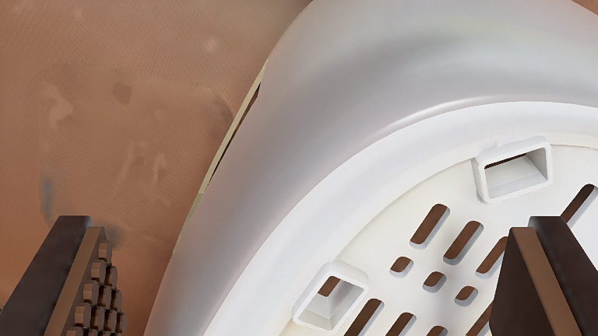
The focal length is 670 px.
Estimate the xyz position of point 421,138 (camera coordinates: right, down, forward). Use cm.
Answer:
(2.4, -0.6, 13.2)

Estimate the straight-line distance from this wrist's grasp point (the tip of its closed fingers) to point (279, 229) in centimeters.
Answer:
3.6

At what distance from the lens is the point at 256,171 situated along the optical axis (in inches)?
6.10

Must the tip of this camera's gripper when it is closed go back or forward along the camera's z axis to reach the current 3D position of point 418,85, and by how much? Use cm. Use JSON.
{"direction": "forward", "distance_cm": 2.9}

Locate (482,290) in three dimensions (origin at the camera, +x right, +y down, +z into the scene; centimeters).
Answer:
(4.3, 2.9, 15.7)

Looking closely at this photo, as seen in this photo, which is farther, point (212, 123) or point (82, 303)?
point (212, 123)

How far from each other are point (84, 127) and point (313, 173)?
198mm

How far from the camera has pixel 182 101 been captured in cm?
29.5

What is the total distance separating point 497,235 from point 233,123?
0.494 ft

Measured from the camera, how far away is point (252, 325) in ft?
0.505

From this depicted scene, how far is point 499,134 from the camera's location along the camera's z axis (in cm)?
13.6

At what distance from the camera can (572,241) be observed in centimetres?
9.0

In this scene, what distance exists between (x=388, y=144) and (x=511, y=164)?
35 millimetres

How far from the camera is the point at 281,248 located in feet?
0.466

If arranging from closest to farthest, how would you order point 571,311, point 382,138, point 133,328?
point 571,311
point 382,138
point 133,328

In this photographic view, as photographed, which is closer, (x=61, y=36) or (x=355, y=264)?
(x=355, y=264)

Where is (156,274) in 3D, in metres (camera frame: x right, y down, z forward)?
(-0.070, 0.053, 0.330)

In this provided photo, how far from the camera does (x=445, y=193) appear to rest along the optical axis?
14.5 cm

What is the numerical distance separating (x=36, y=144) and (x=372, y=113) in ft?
0.734

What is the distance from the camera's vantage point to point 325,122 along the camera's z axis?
14.0cm

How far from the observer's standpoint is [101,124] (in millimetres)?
303

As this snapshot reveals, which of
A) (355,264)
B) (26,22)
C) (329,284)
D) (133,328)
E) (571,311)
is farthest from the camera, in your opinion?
(133,328)

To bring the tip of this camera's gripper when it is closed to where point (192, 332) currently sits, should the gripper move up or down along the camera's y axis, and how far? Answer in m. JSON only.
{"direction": "down", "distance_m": 0.024}

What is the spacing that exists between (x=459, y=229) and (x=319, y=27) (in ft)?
0.267

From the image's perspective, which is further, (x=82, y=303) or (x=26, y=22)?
(x=26, y=22)

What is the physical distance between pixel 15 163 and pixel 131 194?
57mm

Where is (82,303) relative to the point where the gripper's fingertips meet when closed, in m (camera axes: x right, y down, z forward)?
(-0.029, 0.003, -0.020)
